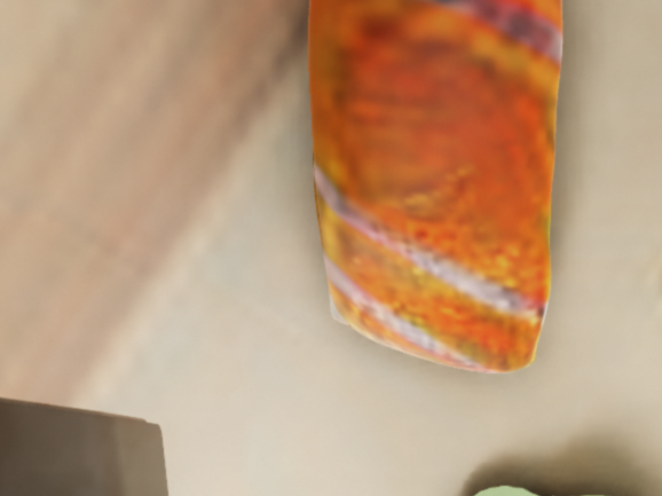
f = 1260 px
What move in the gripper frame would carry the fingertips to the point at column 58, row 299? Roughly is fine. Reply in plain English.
In the gripper's own frame, the offset from the fingertips to the point at column 58, row 299 is 0.06 meters left, 0.02 meters down and 0.06 meters forward.
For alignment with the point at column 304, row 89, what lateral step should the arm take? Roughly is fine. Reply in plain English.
My estimate is 0.02 meters left.
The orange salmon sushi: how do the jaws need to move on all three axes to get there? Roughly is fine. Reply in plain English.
Looks like 0.00 meters left, 0.03 meters up and 0.04 meters forward.
